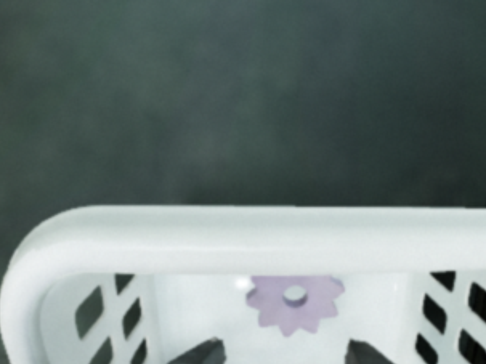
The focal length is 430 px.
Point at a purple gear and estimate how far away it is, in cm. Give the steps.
Position in the image: (281, 313)
Opposite edges: (250, 307), (334, 305)
Size in the image = sqrt((334 - 250)^2 + (307 - 305)^2) = 84 px
Real size: about 4.6 cm
Depth = focal length * real size / size in the image = 430 * 4.6 / 84 = 23.5 cm
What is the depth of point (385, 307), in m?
0.244
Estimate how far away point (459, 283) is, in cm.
18.8
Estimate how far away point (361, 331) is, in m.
0.247
